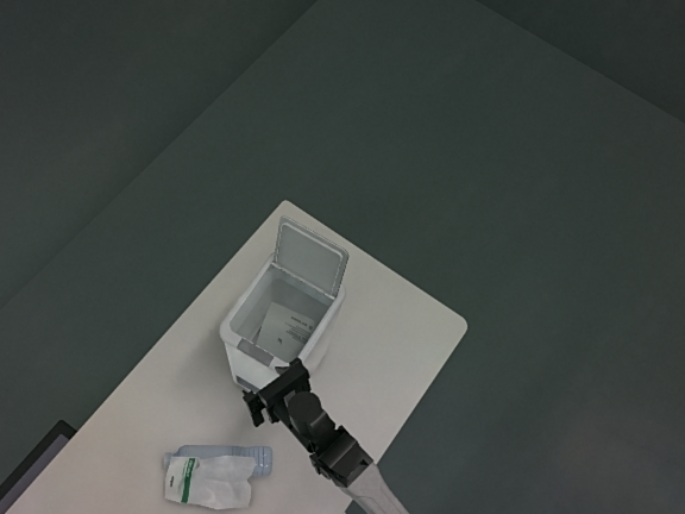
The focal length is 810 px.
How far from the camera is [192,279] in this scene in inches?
113.29

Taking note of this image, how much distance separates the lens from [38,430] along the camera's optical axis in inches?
101.97

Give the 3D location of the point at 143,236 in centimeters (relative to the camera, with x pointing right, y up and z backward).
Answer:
(-71.9, 7.5, -293.4)

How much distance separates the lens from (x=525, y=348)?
288.7 centimetres

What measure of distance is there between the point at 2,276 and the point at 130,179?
0.568 m

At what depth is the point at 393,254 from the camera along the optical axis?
300.4 centimetres

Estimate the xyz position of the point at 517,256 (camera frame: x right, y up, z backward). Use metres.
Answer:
(0.666, 0.002, -3.054)

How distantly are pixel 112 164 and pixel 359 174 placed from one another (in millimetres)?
937

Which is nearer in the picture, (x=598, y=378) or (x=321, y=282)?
(x=321, y=282)

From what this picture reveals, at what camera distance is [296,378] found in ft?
4.545

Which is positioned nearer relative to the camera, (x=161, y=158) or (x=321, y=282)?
(x=321, y=282)

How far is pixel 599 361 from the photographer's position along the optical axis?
2.894 m

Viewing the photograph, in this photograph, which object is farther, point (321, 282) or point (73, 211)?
point (73, 211)

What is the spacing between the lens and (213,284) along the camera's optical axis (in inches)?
81.02

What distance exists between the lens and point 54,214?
293.8cm

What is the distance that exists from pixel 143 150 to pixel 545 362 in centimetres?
169.2

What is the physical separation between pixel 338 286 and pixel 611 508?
5.098ft
